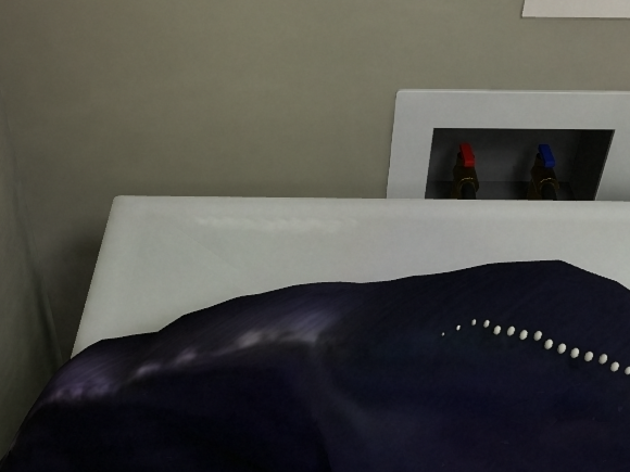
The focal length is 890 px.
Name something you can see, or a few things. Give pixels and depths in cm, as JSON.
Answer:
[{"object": "navy blue cloth", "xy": [608, 461], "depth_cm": 48.3}]

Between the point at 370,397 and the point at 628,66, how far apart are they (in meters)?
0.578

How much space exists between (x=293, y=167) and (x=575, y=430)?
0.553 metres

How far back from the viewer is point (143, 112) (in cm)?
93.1

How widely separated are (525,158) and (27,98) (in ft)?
1.867

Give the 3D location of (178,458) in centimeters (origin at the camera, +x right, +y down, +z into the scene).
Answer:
(-8.0, 13.0, 51.1)

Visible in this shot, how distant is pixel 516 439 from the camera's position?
475 millimetres

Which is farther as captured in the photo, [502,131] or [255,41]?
[502,131]

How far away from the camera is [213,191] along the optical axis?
0.994 metres

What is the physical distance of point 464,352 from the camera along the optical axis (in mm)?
483

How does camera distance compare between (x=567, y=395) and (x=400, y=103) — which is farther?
(x=400, y=103)

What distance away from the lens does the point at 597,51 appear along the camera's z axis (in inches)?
35.51

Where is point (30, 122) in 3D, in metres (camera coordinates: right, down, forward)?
(-0.296, -0.118, 0.935)

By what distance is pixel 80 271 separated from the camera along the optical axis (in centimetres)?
106.1

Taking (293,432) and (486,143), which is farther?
(486,143)

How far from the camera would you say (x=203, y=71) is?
90.4 centimetres

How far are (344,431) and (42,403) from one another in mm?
181

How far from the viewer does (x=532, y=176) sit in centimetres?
103.1
